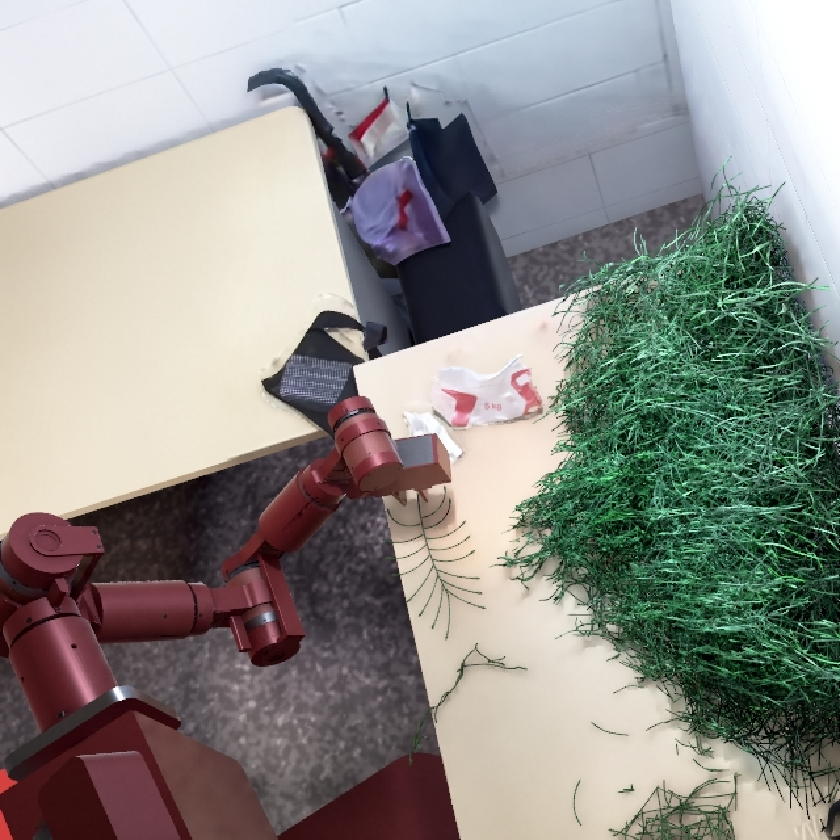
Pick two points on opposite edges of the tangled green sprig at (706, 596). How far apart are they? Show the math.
True size ~ 3.8 cm
Edge pixels: (691, 600), (723, 593)
Apparent size = sqrt((723 - 691)**2 + (600 - 593)**2) = 33 px
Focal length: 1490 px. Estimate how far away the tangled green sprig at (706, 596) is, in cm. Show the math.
Distance from the camera = focal length * true size / apparent size = 1490 * 3.8 / 33 = 171.6 cm
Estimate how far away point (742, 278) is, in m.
1.86
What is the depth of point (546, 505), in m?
2.00
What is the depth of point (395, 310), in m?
2.77
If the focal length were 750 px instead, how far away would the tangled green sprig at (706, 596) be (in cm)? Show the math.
Distance from the camera = focal length * true size / apparent size = 750 * 3.8 / 33 = 86.4 cm
